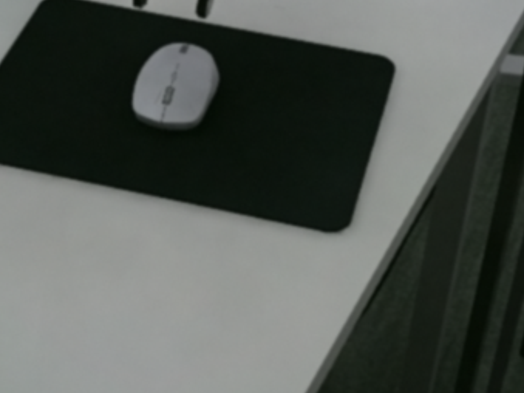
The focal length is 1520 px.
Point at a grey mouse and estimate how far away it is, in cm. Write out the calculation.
Position in the image: (158, 101)
Endpoints: (141, 69), (209, 103)
Size in pixels = √((209 − 141)² + (103 − 69)²) = 76 px
True size ≈ 6.0 cm
Distance from the camera = focal length × true size ÷ size in pixels = 1520 × 6.0 ÷ 76 = 120.0 cm
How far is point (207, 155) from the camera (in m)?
1.171
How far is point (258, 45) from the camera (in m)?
1.295
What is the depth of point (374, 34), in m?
1.324
